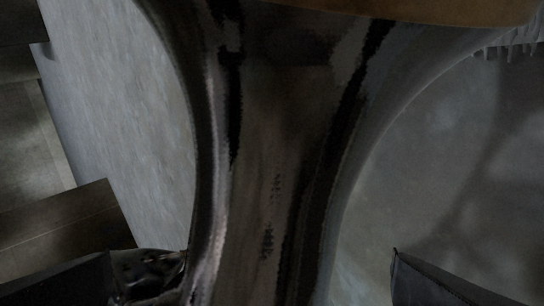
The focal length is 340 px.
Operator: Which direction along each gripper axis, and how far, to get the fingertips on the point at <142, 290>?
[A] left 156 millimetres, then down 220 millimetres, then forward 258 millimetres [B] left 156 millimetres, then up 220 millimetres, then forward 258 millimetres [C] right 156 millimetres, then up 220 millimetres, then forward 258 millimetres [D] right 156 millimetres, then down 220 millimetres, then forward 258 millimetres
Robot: A
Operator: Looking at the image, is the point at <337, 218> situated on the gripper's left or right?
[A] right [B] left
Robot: A
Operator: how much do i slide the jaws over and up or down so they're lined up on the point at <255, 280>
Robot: right 1 millimetre, then down 15 millimetres
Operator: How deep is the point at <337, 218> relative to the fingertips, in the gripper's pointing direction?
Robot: 20 millimetres
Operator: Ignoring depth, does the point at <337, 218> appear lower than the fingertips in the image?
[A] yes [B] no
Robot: B
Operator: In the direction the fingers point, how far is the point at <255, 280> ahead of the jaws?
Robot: 14 millimetres
